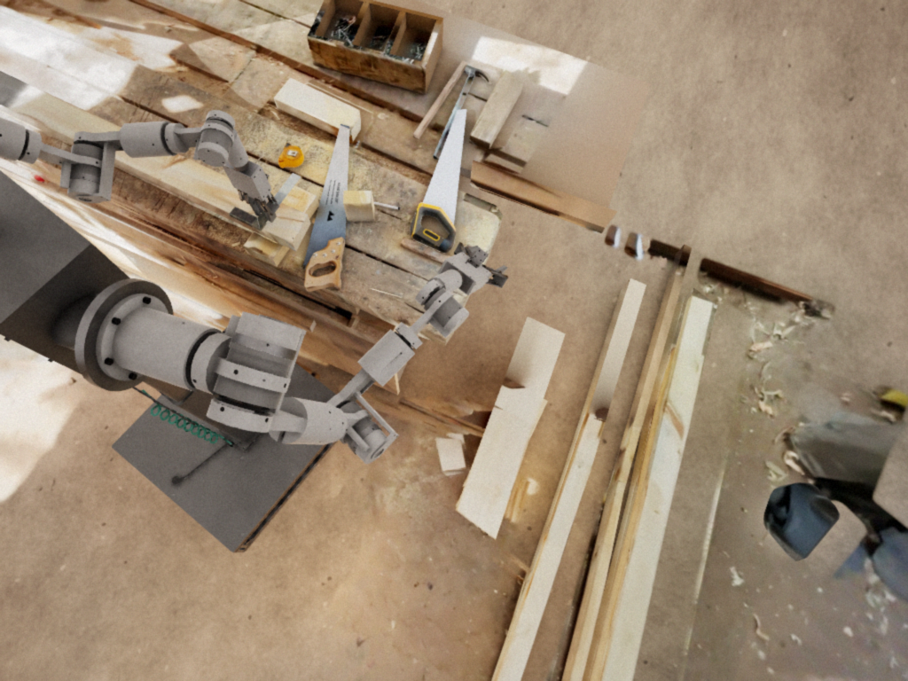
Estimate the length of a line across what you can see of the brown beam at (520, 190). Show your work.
Real span ≈ 45.8 cm
Edge pixels: (471, 173), (609, 222)
Apparent span = sqrt((609 - 471)^2 + (222 - 173)^2) = 146 px
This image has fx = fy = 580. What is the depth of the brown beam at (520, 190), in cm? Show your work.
Distance = focal length * real span / apparent span = 580 * 45.8 / 146 = 181.9 cm
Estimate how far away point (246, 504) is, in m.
1.936
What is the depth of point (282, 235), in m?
1.604
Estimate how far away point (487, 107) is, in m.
1.900
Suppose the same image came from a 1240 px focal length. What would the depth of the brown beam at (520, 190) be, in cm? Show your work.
Distance = focal length * real span / apparent span = 1240 * 45.8 / 146 = 389.0 cm
